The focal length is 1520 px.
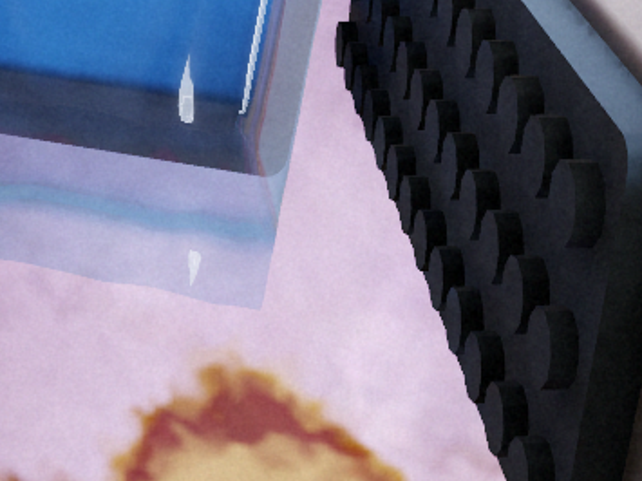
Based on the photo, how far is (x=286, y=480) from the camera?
5.58 inches

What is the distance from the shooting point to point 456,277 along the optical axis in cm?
7.4

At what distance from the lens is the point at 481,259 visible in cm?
6.7

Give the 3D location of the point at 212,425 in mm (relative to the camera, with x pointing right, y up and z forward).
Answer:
(-10, -18, 143)

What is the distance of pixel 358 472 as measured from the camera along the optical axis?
142 millimetres

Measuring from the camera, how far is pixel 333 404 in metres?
0.14

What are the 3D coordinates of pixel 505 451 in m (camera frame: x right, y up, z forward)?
(0.008, -0.009, 0.064)

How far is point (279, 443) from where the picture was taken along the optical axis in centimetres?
14.2

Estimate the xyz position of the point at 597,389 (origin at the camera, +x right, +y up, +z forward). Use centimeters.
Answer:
(1.0, -0.5, 5.6)

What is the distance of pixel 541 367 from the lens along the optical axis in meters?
0.06

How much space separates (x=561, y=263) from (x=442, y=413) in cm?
8.5

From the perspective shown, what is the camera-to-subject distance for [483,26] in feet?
0.23

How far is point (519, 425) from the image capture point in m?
0.06
